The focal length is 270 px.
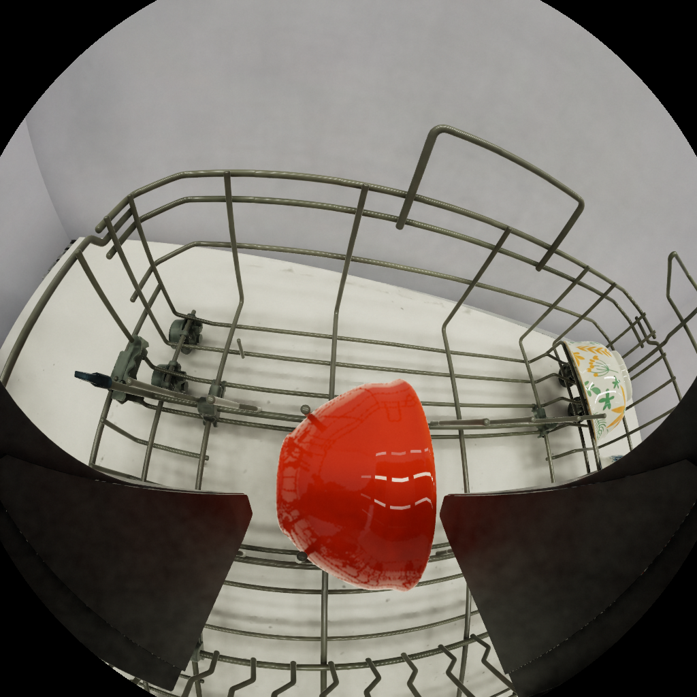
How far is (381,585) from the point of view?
0.259 ft

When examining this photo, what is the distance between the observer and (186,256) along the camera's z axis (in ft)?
0.986

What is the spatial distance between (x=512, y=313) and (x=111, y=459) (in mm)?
537

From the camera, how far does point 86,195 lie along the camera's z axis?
0.233 m

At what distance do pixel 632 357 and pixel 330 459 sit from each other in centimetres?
70.8

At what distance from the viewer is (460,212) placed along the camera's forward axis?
0.520 ft

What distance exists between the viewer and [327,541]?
8.2 cm

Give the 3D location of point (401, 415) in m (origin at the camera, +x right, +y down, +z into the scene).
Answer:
(0.020, 0.025, 0.099)

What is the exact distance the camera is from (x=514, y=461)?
238 millimetres

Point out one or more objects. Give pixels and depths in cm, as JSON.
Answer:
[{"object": "red bowl", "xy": [346, 454], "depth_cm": 9.2}, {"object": "grey wire dish rack", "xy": [119, 384], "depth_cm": 12.2}]

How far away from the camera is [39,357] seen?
182mm

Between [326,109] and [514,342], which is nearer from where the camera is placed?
[326,109]

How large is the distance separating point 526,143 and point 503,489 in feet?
1.124

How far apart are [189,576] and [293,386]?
0.652ft

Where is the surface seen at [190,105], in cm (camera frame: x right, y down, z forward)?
(-16.0, -24.6, 16.6)

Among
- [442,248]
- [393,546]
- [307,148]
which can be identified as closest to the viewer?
[393,546]

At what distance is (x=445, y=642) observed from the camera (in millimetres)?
131

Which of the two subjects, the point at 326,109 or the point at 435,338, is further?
the point at 435,338
